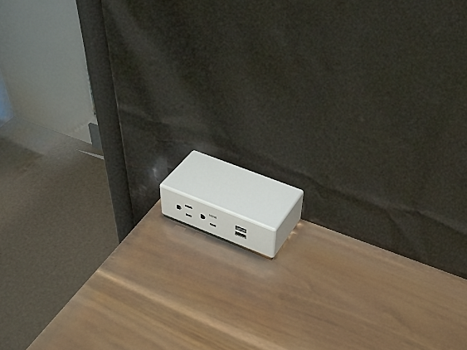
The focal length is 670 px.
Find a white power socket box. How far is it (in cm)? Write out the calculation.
Position in the image: (197, 187)
Edge pixels: (167, 176), (293, 228)
Apparent size = √((293 - 167)² + (228 - 176)²) = 136 px
True size ≈ 14.8 cm
Distance from the camera = focal length × true size / apparent size = 670 × 14.8 / 136 = 72.9 cm
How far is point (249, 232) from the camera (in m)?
0.703
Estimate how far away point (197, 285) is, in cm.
68.9
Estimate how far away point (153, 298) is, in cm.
67.6
